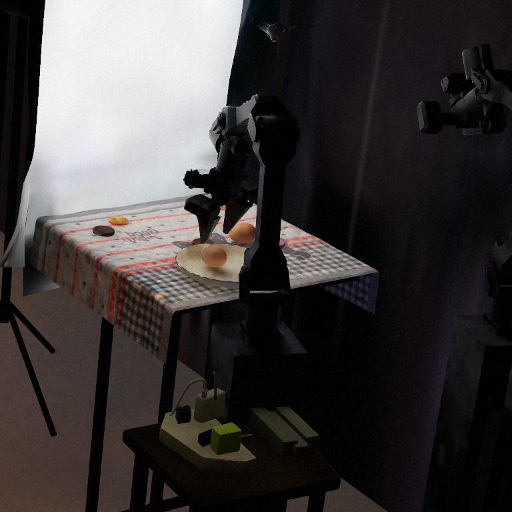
Input: how wide would u say the brown egg at (211, 257) is
A. 3 cm
B. 5 cm
Output: B. 5 cm
